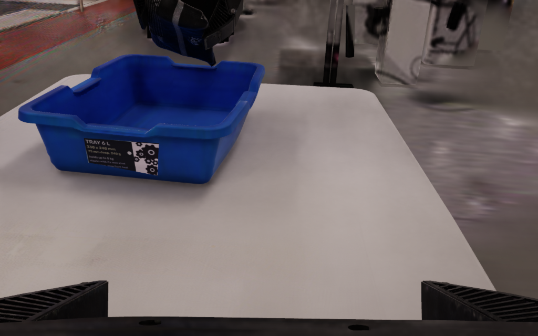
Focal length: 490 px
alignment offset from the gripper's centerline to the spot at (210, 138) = 59 mm to the left, 95 mm up
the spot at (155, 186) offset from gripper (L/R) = 127 mm to the left
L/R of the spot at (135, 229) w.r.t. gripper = left
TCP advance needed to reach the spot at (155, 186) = 377 mm
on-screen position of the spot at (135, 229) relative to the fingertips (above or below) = above
